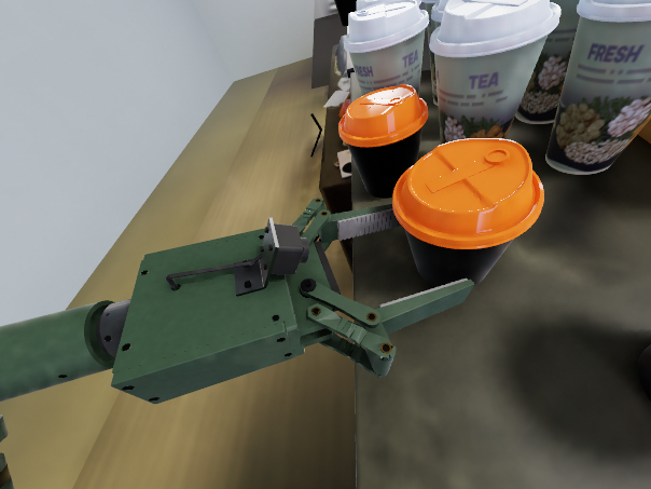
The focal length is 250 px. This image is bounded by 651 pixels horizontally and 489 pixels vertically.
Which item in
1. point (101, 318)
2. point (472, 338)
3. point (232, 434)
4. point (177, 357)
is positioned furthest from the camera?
point (232, 434)

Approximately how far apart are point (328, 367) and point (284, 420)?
0.30 m

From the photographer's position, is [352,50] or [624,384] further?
[352,50]

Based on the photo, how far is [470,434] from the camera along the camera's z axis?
14.4cm

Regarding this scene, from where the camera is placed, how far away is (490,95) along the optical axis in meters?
0.21

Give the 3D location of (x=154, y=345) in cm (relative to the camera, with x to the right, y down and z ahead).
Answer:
(-9.0, 5.6, 14.0)

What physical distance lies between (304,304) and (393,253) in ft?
0.42

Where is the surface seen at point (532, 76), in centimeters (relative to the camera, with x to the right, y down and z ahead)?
(24.3, -19.2, 28.1)

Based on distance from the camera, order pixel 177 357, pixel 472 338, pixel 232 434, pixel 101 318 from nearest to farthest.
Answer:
pixel 177 357 → pixel 101 318 → pixel 472 338 → pixel 232 434

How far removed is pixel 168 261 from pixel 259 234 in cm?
6.3

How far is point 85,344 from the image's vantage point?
0.15m

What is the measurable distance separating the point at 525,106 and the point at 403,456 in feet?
1.32

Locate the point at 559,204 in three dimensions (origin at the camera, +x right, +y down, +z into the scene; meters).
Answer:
(0.230, -0.037, 0.226)

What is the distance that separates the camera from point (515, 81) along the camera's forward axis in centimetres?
19.9

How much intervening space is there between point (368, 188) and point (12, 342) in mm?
303

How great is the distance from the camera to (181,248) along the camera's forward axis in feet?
0.63

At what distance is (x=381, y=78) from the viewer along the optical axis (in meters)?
0.29

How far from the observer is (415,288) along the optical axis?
21.9 centimetres

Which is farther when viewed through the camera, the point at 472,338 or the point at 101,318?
the point at 472,338

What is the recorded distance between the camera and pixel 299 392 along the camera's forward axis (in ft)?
3.96

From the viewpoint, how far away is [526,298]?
18.4 centimetres

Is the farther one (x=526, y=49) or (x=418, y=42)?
(x=418, y=42)

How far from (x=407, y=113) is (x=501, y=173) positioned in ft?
0.40
